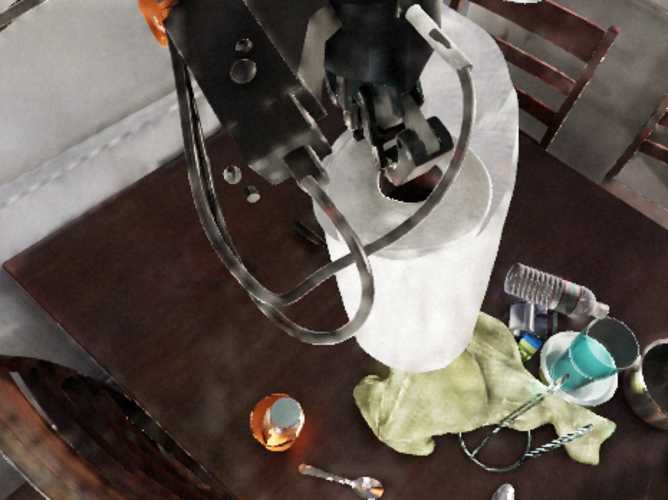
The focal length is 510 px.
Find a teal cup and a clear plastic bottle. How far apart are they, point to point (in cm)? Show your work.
Teal cup: pixel (599, 339), depth: about 86.5 cm
Clear plastic bottle: pixel (543, 286), depth: about 95.5 cm
Offset across the image: about 10.9 cm
Depth offset = 95.5 - 86.5 = 9.0 cm
Straight-line distance = sqrt(offset across the image^2 + depth offset^2) = sqrt(10.9^2 + 9.0^2) = 14.1 cm
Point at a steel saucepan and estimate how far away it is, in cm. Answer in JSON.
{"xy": [658, 385], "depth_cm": 94.8}
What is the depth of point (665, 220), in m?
1.58
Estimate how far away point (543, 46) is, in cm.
169.5
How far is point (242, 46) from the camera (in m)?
0.20
